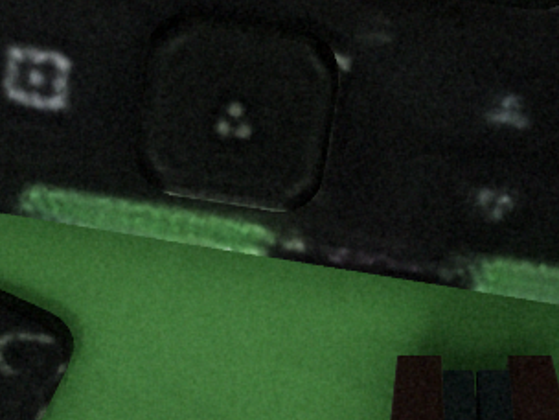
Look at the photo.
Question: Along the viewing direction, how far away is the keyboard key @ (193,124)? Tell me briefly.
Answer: Somewhere near 11.6 centimetres.

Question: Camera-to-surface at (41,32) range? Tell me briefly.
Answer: Looks like 11.7 centimetres.

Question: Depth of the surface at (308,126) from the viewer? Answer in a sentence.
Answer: It's 11.6 centimetres away.

